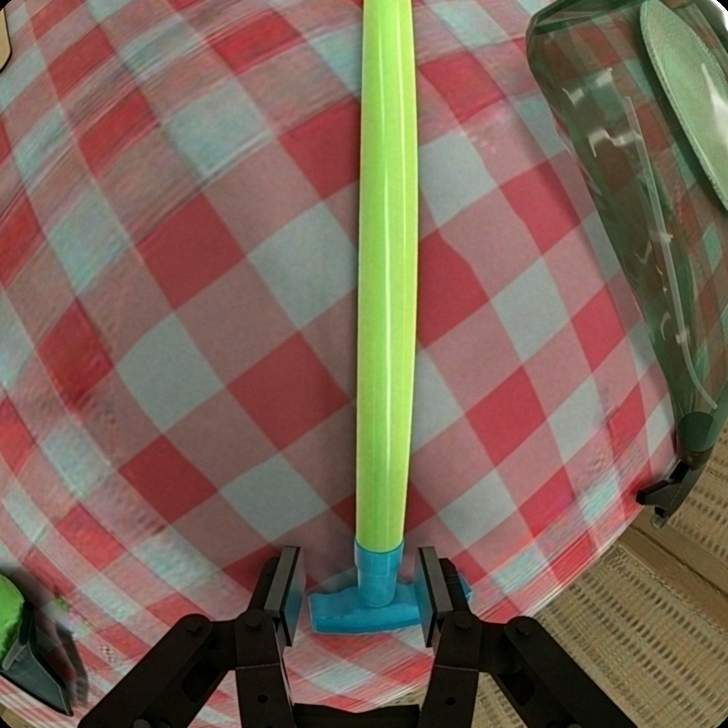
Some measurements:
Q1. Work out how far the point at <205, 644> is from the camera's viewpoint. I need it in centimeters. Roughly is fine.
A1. 7 cm

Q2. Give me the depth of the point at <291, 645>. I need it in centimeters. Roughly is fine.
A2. 9 cm

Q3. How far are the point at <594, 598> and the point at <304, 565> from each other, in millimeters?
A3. 427 mm

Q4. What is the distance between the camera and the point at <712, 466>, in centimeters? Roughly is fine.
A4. 30 cm

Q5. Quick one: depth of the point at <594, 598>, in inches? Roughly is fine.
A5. 12 in

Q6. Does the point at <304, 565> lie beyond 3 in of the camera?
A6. yes

